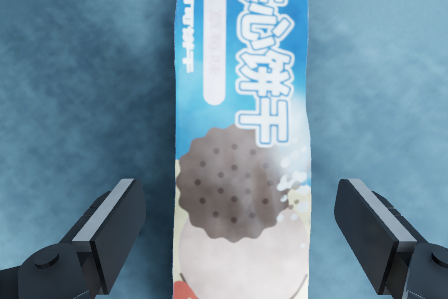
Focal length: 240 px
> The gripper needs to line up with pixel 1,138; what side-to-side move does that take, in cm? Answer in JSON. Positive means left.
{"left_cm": 13.6}
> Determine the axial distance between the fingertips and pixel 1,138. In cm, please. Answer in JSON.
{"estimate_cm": 3.3}
